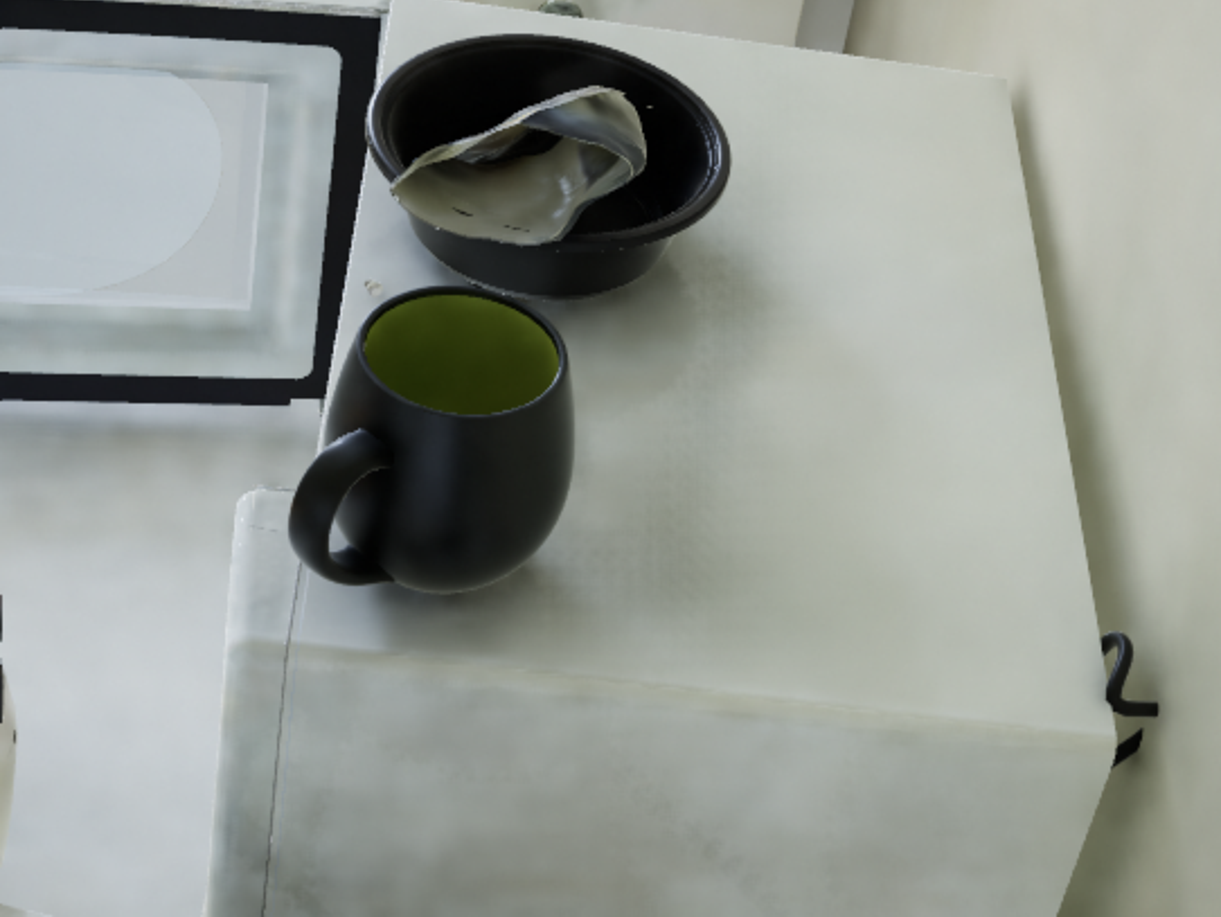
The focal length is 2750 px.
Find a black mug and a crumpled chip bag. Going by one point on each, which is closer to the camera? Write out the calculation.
Black mug: at (489, 393), depth: about 119.5 cm
Crumpled chip bag: at (573, 154), depth: about 134.4 cm
Depths: 119.5 < 134.4
Answer: black mug
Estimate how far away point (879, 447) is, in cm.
129.4
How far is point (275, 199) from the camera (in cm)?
160.3
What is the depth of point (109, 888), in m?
1.407
